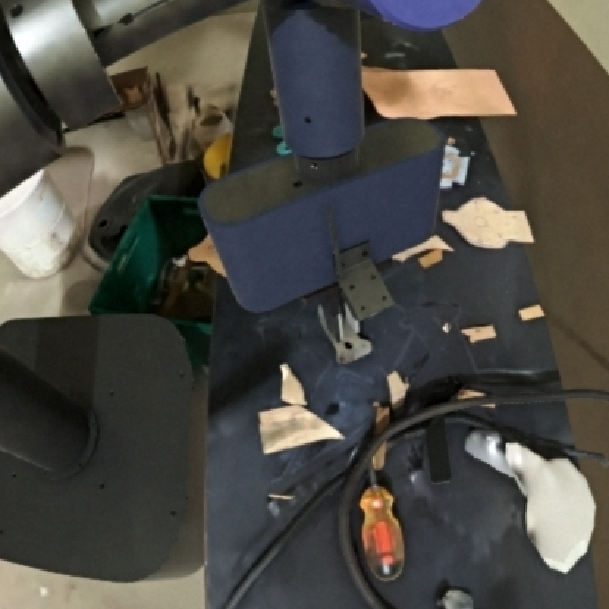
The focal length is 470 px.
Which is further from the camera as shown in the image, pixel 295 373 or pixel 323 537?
pixel 295 373

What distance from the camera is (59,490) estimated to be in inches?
32.49

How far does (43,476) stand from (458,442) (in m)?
0.850

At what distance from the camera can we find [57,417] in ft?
2.505

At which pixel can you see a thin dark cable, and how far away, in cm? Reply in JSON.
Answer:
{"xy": [282, 539], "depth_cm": 33.2}

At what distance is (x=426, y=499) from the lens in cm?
34.4

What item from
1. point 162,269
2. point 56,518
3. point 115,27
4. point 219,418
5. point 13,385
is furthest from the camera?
point 162,269

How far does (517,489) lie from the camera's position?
339 mm

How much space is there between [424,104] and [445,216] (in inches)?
7.66

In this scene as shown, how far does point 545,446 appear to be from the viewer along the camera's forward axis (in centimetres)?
34.8

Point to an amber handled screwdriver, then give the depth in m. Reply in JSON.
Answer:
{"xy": [389, 537], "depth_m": 0.307}

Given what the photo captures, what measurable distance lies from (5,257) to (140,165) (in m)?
0.696

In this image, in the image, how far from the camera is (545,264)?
58.1 cm

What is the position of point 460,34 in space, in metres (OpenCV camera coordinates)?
(0.322, -0.581, 0.855)

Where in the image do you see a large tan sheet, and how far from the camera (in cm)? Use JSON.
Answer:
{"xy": [382, 88], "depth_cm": 58.7}

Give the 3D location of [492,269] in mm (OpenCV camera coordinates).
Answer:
(189, -36, 448)

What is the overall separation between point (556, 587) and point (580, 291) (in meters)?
0.337

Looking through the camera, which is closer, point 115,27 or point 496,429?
point 115,27

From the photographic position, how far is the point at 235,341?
0.428 meters

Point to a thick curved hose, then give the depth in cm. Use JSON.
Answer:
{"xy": [380, 442], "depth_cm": 34.5}

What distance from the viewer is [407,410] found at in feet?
1.258
